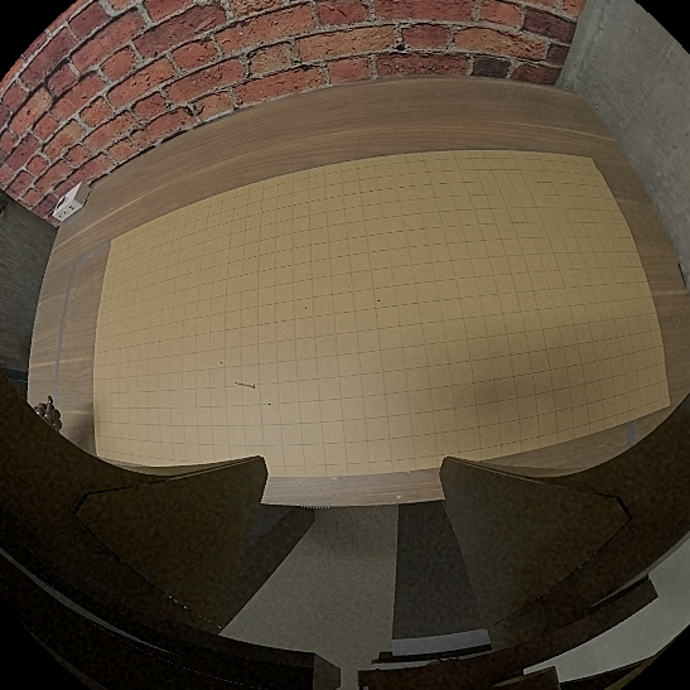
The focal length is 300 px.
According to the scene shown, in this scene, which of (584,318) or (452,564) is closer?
(584,318)

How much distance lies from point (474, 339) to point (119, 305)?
1.898ft

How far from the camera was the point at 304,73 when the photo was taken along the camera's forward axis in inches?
16.89

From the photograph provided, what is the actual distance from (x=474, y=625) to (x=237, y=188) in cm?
76.2

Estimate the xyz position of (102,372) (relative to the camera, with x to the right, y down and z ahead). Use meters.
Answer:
(-0.439, 0.052, 0.424)

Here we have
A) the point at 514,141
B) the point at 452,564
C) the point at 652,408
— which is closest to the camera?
the point at 652,408

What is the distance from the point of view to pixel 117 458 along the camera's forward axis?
0.387 m

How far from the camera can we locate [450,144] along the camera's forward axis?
1.277 feet

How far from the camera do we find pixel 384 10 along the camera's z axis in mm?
291

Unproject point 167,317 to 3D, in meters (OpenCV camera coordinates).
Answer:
(-0.276, -0.042, 0.413)

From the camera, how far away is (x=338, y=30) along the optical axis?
13.17 inches

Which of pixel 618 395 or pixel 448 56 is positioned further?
pixel 448 56

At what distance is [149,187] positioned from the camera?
502 millimetres

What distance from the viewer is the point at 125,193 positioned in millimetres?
522

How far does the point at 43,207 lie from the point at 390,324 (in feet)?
3.846

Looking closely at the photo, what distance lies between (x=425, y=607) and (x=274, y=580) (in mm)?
1137

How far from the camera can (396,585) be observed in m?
0.414
